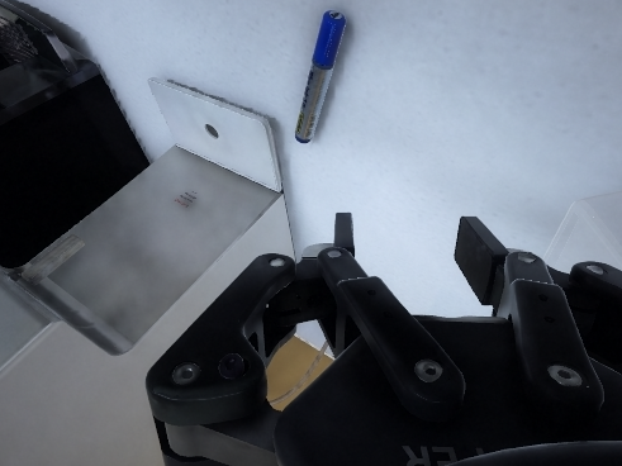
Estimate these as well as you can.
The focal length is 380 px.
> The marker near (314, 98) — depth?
31 cm
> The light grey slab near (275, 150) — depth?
42 cm
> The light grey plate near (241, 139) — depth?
41 cm
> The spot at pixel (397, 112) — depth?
30 cm
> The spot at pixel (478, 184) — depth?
30 cm
